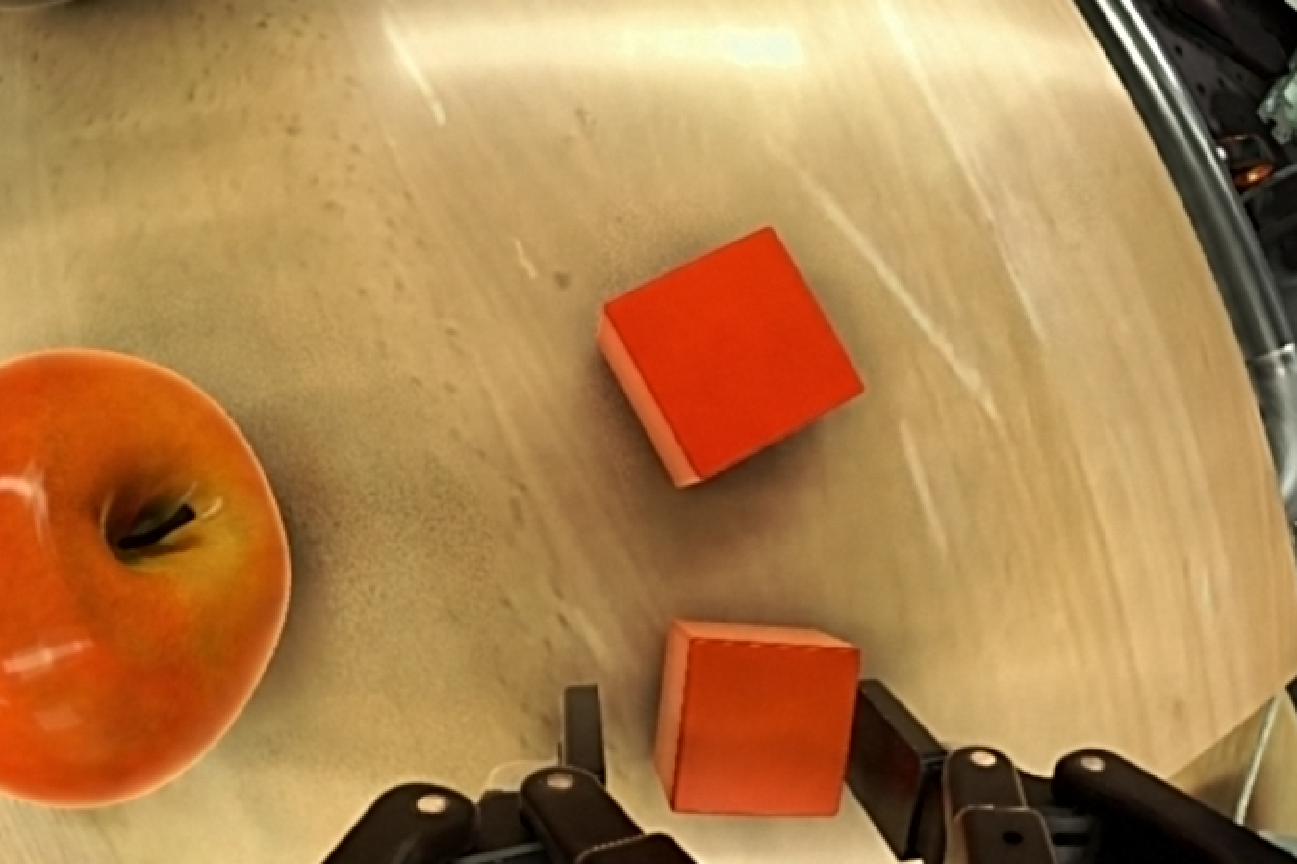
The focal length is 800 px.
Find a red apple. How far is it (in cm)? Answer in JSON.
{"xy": [43, 568], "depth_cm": 9.0}
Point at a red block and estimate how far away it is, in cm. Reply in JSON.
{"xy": [691, 366], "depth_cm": 13.6}
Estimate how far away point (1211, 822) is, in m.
0.083
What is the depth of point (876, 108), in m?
0.164
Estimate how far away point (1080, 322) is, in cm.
16.6
